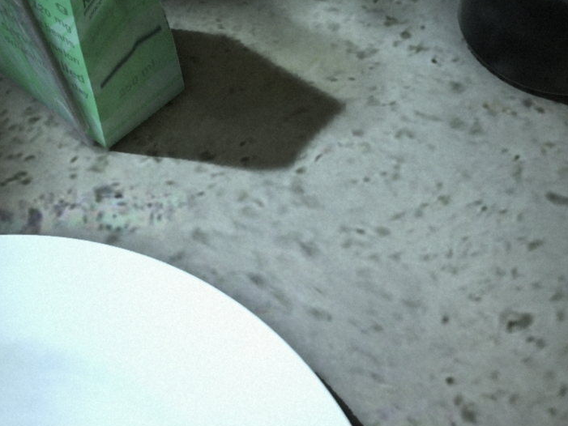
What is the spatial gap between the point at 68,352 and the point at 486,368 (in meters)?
0.128

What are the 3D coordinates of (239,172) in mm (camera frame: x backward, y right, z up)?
(-249, -16, 15)

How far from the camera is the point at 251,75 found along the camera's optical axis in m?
0.275

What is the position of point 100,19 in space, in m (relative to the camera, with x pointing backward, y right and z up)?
(-0.220, -0.059, 0.063)

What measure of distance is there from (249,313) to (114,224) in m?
0.066

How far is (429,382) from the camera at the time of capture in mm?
211

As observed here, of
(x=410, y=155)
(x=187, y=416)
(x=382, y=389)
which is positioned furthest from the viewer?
(x=410, y=155)

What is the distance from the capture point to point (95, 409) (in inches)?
7.59

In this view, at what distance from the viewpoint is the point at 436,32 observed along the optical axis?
0.973 ft

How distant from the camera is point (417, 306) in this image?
0.225 meters

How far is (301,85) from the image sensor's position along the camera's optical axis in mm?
274

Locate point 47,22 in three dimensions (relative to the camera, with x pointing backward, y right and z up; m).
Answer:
(-0.214, -0.075, 0.060)

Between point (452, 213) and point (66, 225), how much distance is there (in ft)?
0.447

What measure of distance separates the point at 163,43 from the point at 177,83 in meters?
0.019

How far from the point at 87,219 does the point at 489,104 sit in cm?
16.4

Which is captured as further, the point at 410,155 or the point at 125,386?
the point at 410,155

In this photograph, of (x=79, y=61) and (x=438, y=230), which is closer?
(x=79, y=61)

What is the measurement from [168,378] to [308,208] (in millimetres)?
82

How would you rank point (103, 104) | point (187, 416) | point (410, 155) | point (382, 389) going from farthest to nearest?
point (410, 155), point (103, 104), point (382, 389), point (187, 416)

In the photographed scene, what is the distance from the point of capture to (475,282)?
231mm

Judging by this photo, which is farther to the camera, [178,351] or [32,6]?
[32,6]

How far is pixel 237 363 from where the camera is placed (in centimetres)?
19.1

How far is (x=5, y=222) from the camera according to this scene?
0.758ft
